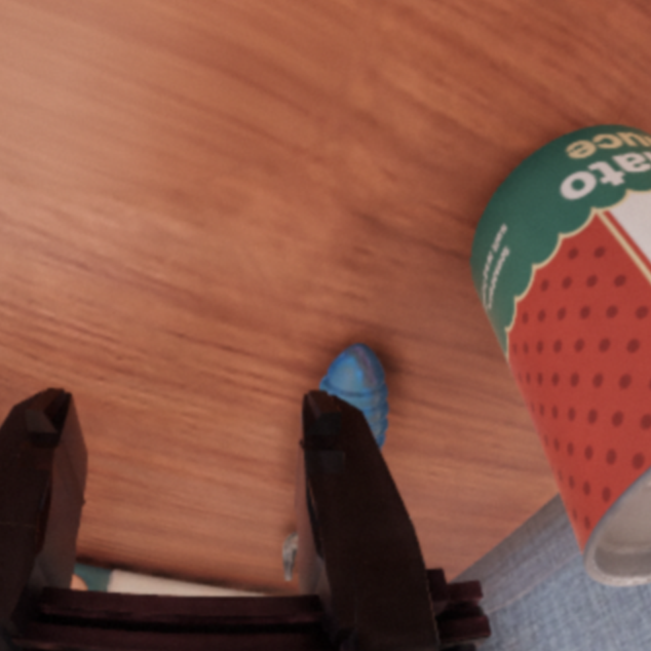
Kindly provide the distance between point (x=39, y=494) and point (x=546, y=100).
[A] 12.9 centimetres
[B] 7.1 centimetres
[A]
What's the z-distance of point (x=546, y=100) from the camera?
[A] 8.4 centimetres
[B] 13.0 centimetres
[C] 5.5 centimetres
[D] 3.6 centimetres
[B]
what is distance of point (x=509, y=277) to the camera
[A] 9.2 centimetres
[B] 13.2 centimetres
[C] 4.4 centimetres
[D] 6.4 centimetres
[B]
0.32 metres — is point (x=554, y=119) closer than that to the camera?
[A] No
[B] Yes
[B]
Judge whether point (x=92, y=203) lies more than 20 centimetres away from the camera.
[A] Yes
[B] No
[B]
